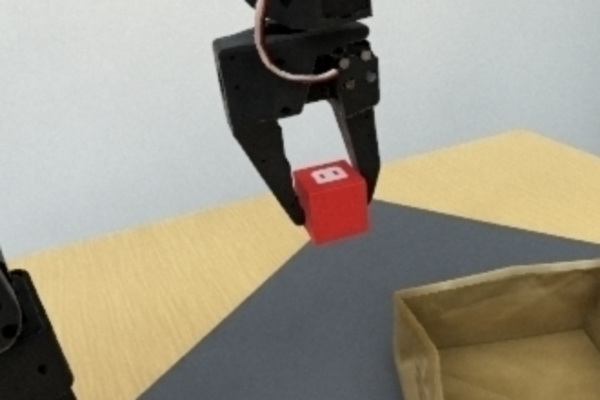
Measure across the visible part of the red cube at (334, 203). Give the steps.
Physical size ~ 4.0 cm
Opposite edges: (324, 163), (343, 238)
Apparent size = sqrt((343 - 324)**2 + (238 - 163)**2) = 77 px
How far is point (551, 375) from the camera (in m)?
0.248
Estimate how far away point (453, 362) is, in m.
0.262
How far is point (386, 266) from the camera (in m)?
0.357
